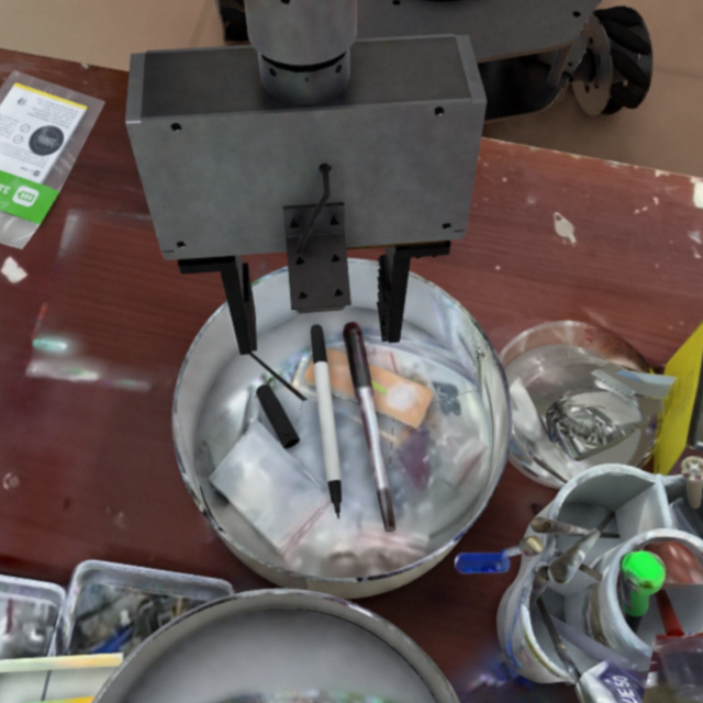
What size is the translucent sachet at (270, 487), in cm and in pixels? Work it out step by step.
Physical span ≈ 7.2 cm
Edge pixels: (231, 448), (307, 524)
Span in pixels = √((307 - 231)² + (524 - 448)²) = 107 px
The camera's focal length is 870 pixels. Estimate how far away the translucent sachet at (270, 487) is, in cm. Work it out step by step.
Distance = focal length × physical span / span in pixels = 870 × 7.2 / 107 = 58.5 cm
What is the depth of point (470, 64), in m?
0.36
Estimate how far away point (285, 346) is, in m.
0.61
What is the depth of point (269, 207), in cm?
38.1
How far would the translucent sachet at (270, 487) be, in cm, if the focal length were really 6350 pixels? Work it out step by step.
Distance = focal length × physical span / span in pixels = 6350 × 7.2 / 107 = 427.3 cm
